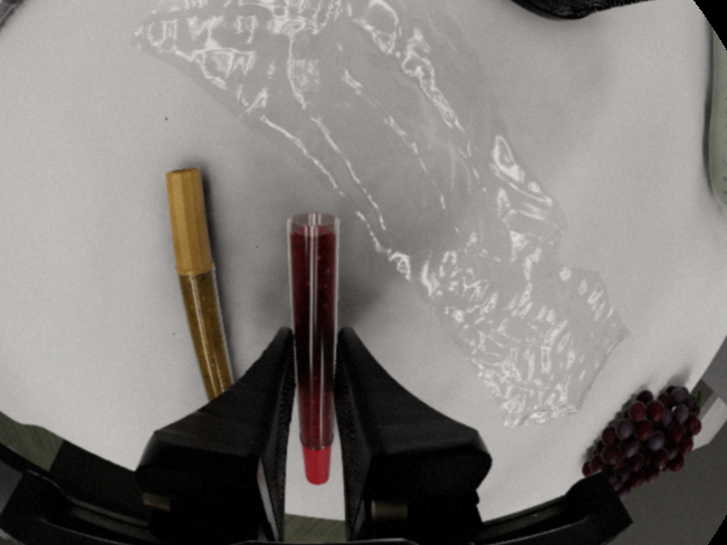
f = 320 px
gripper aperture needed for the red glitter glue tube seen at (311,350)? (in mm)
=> 14 mm
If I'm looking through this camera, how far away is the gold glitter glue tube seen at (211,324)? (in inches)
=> 4.7 in
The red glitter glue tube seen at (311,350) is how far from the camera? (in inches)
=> 4.0 in
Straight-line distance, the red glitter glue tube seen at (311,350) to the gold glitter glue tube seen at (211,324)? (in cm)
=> 4.4 cm
